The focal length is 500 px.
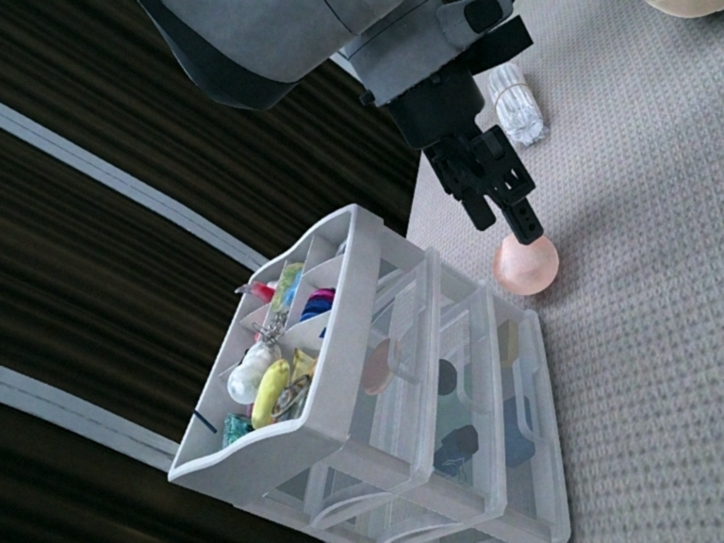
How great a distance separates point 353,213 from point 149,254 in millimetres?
779

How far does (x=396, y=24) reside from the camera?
0.38 metres

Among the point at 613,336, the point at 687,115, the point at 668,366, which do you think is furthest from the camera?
the point at 687,115

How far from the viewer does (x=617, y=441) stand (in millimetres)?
349

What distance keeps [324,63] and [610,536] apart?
41.18 inches

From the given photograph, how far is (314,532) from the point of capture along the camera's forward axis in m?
0.39

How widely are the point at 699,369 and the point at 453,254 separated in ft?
1.29

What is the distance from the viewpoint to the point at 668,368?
0.34 meters

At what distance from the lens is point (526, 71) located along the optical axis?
801 mm

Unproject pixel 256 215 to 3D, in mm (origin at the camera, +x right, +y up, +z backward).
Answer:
(-253, 135, -1204)

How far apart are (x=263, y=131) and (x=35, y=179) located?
1.543 ft

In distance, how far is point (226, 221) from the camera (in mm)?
1191

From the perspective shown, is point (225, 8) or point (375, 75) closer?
point (225, 8)

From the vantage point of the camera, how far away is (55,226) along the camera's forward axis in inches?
38.16

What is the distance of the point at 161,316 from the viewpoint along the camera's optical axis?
1.00m

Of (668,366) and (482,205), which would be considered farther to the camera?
(482,205)

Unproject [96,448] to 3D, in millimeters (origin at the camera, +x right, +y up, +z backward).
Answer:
(-426, -283, -802)

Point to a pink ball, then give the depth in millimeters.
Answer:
(534, 258), 457 millimeters
